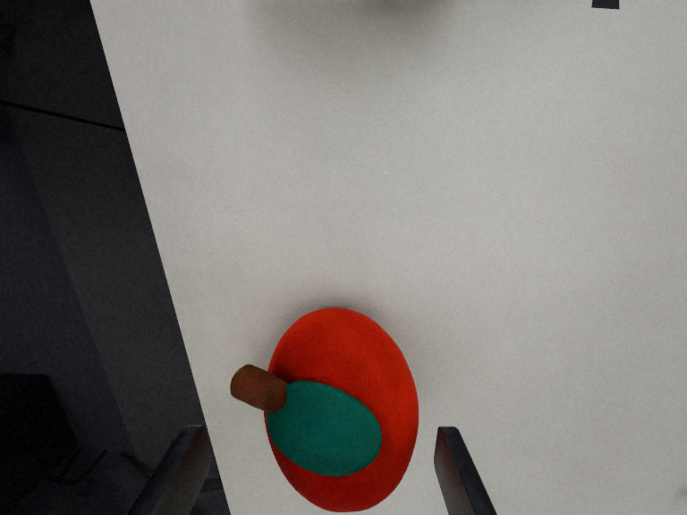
The red toy fruit at (348, 392) appears at a camera distance of 9 cm.
Judging by eye, point (617, 282) is 13 cm from the camera.
Of the two, point (335, 419) and point (584, 137), the one nearest the camera is point (335, 419).
Along the camera's viewing axis, point (149, 394) is 122 cm out.
From the viewpoint of this photo, point (667, 377) is 15 cm away.
From the lens, point (531, 267) is about 13 cm away.
Point (29, 299) lies at roughly 109 cm from the camera.
